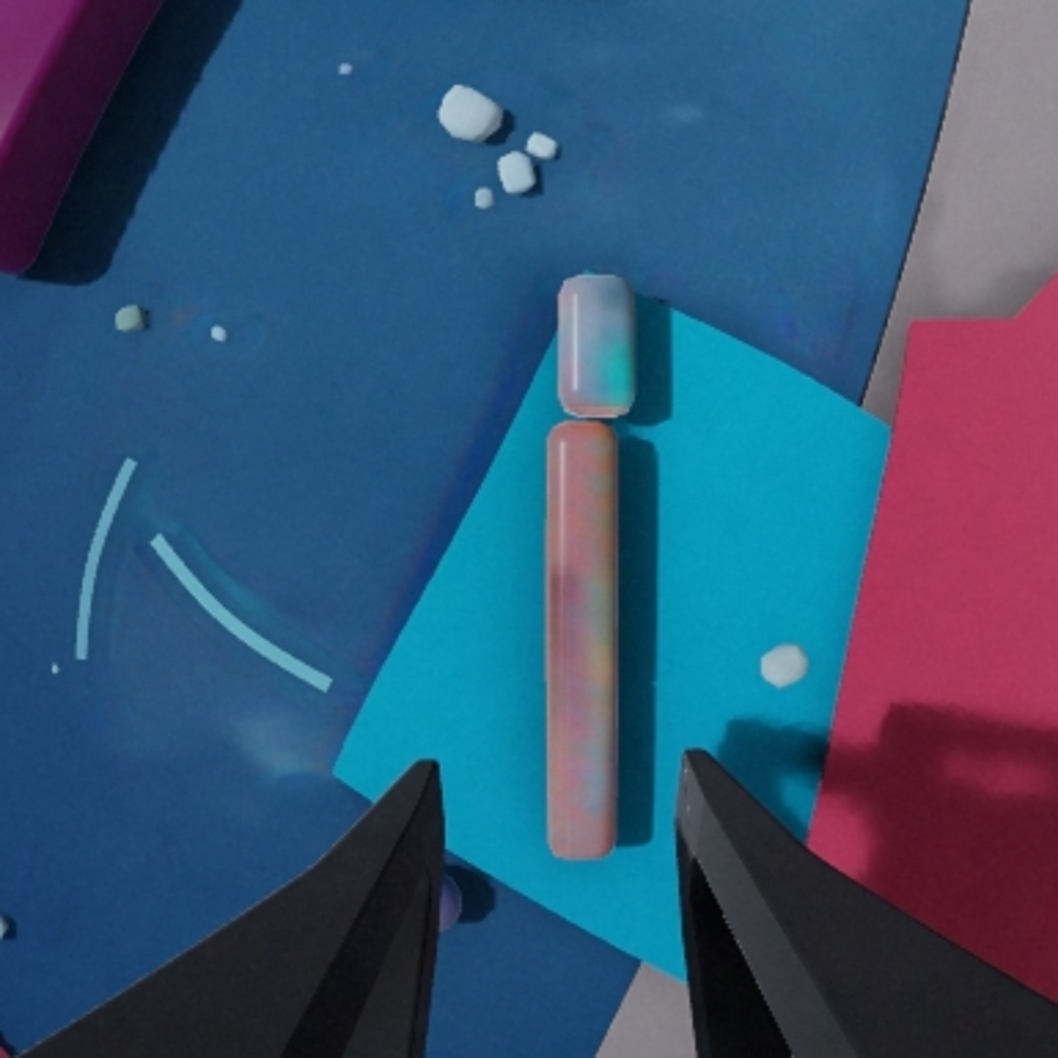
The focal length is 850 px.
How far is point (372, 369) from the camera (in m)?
0.180
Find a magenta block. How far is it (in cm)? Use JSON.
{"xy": [26, 9], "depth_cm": 14.4}
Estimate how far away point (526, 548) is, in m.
0.179
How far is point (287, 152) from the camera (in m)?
0.178
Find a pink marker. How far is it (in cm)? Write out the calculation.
Location: (594, 526)
Endpoints: (582, 421), (582, 860)
Apparent size = 860 - 421 = 439 px
True size ≈ 9.0 cm
Distance from the camera = focal length · true size / apparent size = 850 · 9.0 / 439 = 17.4 cm
